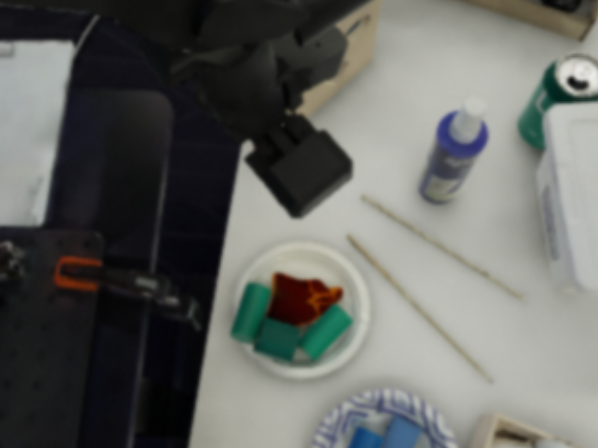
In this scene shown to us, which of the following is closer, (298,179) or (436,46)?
(298,179)

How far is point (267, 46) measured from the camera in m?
0.407

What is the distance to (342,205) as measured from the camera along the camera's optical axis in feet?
2.499

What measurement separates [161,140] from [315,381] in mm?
302

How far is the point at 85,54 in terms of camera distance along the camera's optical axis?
1.723 meters

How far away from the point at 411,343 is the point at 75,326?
35.3cm

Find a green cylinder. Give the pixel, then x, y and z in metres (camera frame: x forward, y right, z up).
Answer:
(257, 303), at (0.686, -0.044, -0.085)

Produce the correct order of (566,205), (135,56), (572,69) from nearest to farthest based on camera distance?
(566,205), (572,69), (135,56)

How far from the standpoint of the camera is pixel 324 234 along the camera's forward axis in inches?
29.54

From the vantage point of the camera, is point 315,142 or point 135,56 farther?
point 135,56

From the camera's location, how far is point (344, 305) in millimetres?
718

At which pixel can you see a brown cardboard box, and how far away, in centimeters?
(522, 4), 81.0 centimeters

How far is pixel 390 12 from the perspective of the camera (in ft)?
2.790

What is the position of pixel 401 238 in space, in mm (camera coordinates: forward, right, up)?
(747, 119, -17)

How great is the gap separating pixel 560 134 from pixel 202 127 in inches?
44.40

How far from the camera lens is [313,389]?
2.270 ft

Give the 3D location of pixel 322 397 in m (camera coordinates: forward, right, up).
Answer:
(0.689, 0.026, -0.187)

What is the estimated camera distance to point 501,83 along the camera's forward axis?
0.811m

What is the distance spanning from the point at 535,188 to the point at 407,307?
0.214 metres
